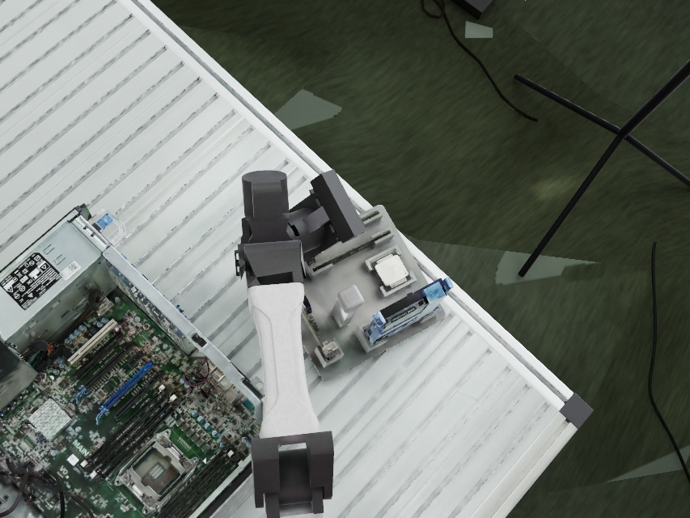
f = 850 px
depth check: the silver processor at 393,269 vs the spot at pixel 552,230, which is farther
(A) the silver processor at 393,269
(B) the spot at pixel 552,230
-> B
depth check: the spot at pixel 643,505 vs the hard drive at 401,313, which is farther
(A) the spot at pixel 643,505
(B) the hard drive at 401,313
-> A
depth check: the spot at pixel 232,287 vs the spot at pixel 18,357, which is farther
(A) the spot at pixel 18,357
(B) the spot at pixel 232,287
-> B
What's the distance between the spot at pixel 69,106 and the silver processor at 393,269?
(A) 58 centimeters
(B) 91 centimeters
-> A
